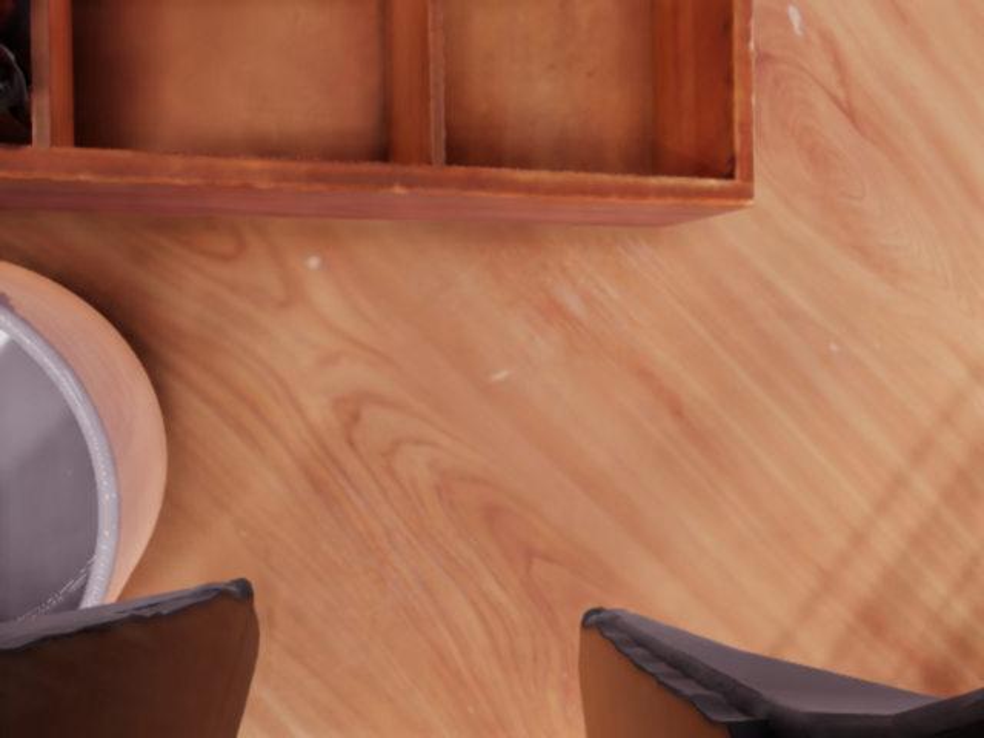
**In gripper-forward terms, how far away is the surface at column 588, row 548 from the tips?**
The surface at column 588, row 548: 12.7cm.

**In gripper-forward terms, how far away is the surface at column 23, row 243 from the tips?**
The surface at column 23, row 243: 12.6cm.

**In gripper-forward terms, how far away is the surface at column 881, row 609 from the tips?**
The surface at column 881, row 609: 14.5cm.

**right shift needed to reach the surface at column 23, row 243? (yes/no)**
no

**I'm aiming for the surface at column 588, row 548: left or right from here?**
I'd say right.

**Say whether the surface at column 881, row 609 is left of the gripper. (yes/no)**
no

